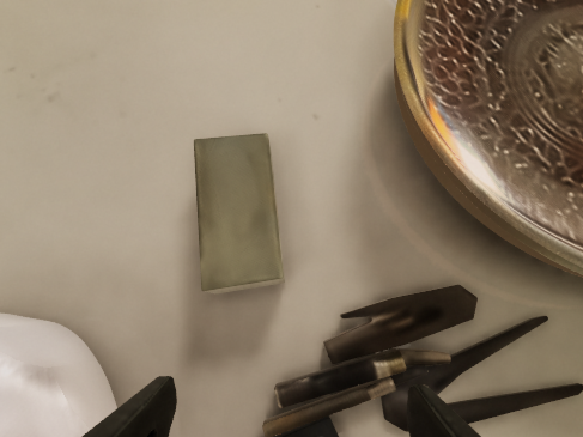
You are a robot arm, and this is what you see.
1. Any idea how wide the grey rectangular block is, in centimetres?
5.3 centimetres
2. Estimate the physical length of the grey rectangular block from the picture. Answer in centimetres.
10.7 centimetres
